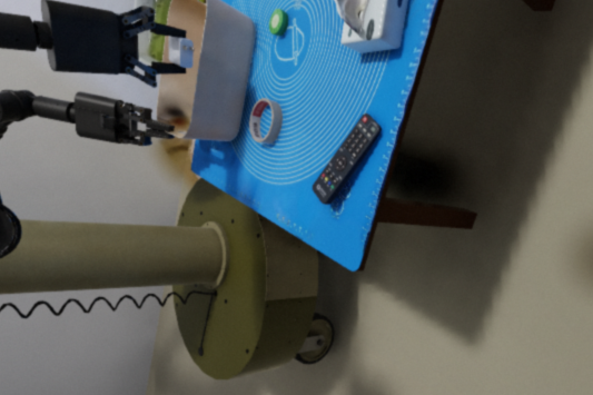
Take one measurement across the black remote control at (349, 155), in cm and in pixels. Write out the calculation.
Physical size ≈ 15.3 cm
Edges: (319, 198), (374, 121)
Size in the image = sqrt((374 - 319)^2 + (198 - 121)^2) = 95 px
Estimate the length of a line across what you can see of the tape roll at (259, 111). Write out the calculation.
Physical size ≈ 8.2 cm
Edges: (260, 142), (271, 100)
Size in the image = sqrt((271 - 260)^2 + (142 - 100)^2) = 43 px
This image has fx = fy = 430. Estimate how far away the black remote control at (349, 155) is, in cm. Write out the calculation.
Depth = focal length * physical size / size in the image = 430 * 15.3 / 95 = 69.3 cm
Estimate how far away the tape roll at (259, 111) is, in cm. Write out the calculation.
Depth = focal length * physical size / size in the image = 430 * 8.2 / 43 = 82.0 cm
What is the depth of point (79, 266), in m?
0.92
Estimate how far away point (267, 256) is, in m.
1.02
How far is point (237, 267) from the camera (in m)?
1.11
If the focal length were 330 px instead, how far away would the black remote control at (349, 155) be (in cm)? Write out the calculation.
Depth = focal length * physical size / size in the image = 330 * 15.3 / 95 = 53.1 cm
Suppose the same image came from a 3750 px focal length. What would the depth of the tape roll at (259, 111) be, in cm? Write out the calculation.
Depth = focal length * physical size / size in the image = 3750 * 8.2 / 43 = 715.1 cm
